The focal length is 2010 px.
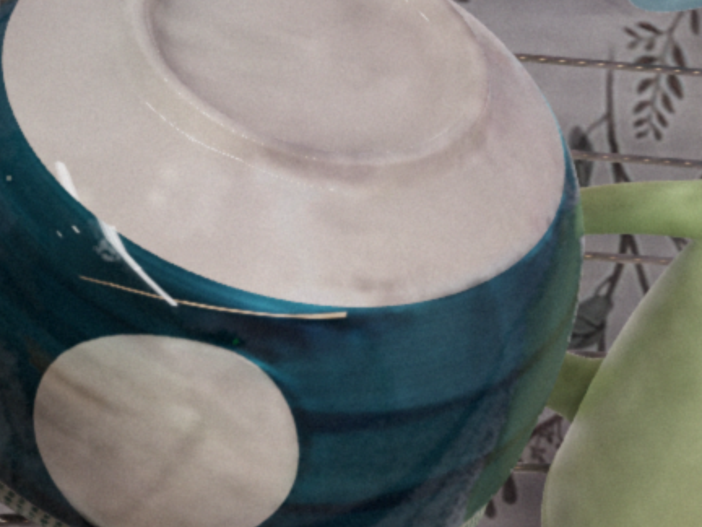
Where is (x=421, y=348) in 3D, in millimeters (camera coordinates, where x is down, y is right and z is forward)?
(12, 10, 293)

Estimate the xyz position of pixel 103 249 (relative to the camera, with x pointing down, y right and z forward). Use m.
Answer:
(-0.002, -0.035, 0.286)

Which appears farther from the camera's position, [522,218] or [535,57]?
[535,57]

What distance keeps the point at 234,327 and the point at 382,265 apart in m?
0.024

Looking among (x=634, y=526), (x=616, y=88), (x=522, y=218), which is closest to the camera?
(x=522, y=218)

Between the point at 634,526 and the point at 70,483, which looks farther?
the point at 634,526

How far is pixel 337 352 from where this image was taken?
0.943 feet

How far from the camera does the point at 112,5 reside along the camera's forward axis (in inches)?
12.15

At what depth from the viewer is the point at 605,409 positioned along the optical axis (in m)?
0.388

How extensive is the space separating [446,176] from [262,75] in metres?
0.032

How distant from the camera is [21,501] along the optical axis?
31.6 centimetres

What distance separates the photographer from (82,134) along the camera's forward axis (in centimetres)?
29.3

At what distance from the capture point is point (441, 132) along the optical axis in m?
0.305

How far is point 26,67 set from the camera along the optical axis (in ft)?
0.991

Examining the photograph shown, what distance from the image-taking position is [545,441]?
18.65 inches

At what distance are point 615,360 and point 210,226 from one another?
128 millimetres

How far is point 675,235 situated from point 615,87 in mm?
176

